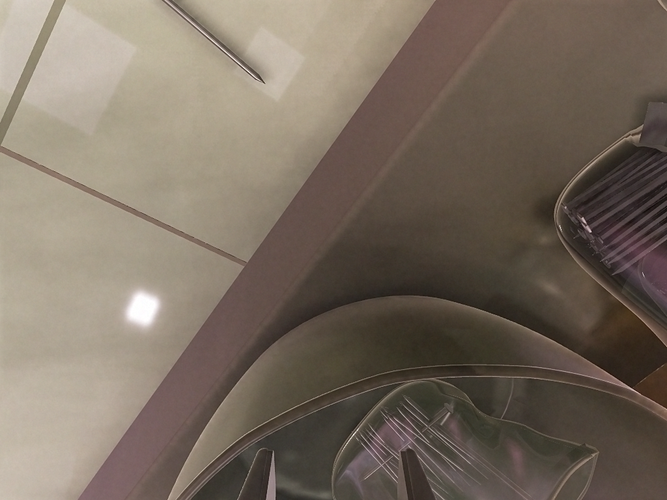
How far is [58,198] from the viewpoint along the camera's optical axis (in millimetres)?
279

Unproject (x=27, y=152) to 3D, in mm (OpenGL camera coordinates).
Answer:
(-153, 49, -264)

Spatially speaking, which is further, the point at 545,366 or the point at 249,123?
the point at 249,123

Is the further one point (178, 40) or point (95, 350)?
point (95, 350)

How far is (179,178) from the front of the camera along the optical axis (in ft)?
0.94

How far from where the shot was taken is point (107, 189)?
282 millimetres

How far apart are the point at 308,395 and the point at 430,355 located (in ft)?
0.14

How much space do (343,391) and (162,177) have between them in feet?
0.56

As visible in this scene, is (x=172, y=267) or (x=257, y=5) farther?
(x=172, y=267)

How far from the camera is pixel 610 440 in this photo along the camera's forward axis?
0.28 meters

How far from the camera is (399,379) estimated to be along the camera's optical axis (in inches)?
6.63

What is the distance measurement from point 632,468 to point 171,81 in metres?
0.30

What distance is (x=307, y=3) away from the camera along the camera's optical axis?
250mm

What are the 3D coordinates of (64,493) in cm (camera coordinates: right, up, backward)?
(-20.5, -18.6, -40.2)

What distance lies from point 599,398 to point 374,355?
0.484 feet

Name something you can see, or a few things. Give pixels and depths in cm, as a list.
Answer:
- silver nail [249,71]: 25.9 cm

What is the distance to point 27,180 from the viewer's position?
0.27m

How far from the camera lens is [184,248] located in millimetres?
308
